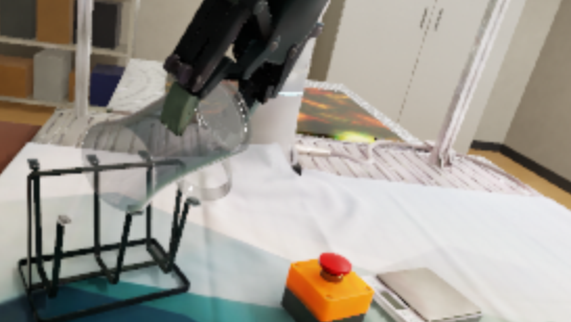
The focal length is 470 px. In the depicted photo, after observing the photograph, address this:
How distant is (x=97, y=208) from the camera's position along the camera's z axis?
23.04 inches

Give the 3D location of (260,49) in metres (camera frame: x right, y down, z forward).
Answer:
(-0.021, -0.075, 0.317)

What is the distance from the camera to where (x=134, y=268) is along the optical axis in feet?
1.977

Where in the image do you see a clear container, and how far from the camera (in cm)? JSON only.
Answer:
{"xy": [128, 174], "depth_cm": 36.6}

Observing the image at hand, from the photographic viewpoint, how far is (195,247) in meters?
0.707

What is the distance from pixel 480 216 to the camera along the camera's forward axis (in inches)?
42.25

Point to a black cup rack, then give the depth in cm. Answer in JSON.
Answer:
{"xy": [63, 222], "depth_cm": 42.9}

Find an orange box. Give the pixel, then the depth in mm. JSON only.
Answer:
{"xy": [312, 306], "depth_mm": 579}

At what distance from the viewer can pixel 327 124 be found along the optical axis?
6.180ft

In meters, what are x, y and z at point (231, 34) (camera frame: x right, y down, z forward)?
(-0.038, -0.079, 0.292)

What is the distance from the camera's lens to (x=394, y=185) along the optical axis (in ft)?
3.739

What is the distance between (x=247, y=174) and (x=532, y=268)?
0.504 metres

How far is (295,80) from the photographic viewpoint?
0.950m

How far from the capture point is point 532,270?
89.7cm

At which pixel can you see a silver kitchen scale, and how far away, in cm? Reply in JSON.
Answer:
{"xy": [421, 297], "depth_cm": 69.8}
